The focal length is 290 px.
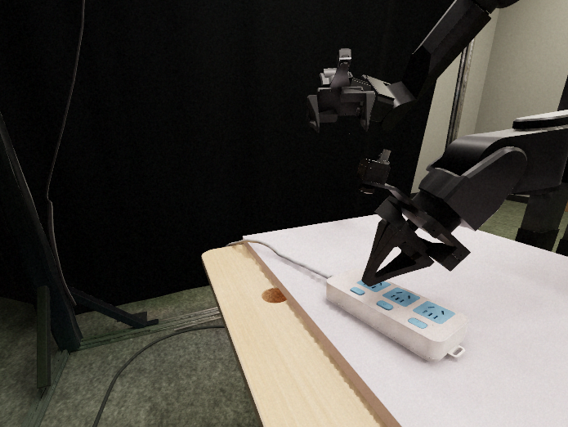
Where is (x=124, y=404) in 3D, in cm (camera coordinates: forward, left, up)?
(92.2, 56.2, -67.6)

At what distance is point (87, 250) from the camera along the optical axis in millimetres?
1360

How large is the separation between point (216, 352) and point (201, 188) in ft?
2.596

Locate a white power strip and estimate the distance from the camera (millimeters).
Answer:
(436, 324), 297 millimeters

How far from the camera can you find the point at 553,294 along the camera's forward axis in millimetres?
398

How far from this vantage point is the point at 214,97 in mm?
1376

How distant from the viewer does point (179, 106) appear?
1.324m

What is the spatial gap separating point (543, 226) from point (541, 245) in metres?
0.057

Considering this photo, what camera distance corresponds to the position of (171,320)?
1.334m

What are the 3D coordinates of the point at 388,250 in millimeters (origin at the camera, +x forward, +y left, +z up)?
(325, -118, -45)

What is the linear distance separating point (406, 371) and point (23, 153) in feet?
4.952

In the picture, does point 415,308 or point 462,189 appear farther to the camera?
point 415,308

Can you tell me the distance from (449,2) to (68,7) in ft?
5.658

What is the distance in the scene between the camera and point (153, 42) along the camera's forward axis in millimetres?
1218

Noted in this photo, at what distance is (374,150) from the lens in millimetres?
1830

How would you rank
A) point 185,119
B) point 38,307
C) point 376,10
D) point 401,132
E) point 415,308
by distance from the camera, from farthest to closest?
1. point 401,132
2. point 376,10
3. point 185,119
4. point 38,307
5. point 415,308

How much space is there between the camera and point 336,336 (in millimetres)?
323

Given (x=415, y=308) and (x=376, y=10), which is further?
(x=376, y=10)
